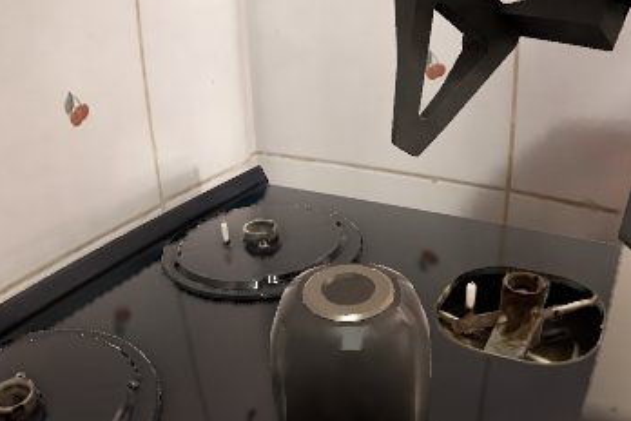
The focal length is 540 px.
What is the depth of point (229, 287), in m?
0.369
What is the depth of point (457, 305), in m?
0.475
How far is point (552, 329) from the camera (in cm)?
43.7
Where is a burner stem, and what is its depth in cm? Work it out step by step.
Pixel: (521, 313)
Endpoints: (503, 337), (516, 272)
Size in pixels = sqrt((516 - 503)^2 + (337 - 272)^2) = 66 px
Real size: about 4.4 cm
Distance = focal length * real size / size in pixels = 540 * 4.4 / 66 = 36.0 cm
